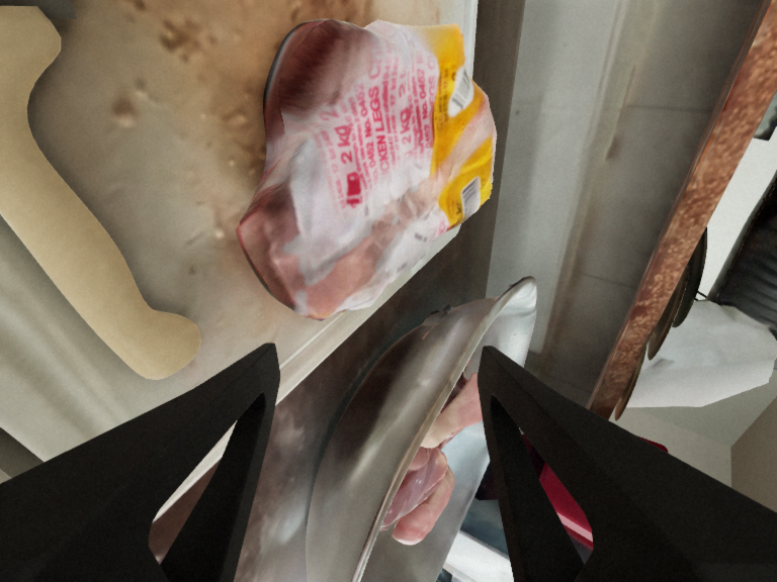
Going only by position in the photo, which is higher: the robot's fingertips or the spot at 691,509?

the robot's fingertips

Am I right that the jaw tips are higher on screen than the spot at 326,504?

yes

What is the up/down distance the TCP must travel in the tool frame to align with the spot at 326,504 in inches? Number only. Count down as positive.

9

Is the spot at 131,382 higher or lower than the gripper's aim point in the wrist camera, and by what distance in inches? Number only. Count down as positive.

2

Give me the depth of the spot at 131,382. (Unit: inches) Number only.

7

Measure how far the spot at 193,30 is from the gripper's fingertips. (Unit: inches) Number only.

6

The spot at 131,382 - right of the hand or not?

no

